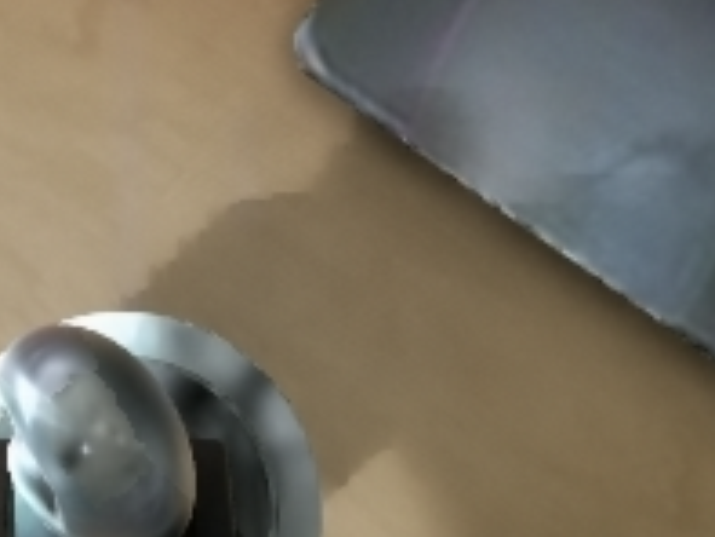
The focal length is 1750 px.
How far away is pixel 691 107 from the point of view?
458 millimetres

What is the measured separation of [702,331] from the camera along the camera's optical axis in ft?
1.474

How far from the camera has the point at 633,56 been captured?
45.8 cm

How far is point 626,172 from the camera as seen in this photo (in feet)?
1.486

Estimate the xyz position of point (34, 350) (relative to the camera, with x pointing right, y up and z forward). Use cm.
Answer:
(-3.3, -0.8, 17.6)

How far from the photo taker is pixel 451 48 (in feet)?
1.482

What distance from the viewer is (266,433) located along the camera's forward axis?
294 millimetres

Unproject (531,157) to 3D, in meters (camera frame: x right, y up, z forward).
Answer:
(0.043, 0.028, 0.450)

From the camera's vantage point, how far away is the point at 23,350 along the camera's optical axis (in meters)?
0.179

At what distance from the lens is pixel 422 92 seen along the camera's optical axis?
44.9cm

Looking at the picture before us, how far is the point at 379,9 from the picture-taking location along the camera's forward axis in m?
0.451
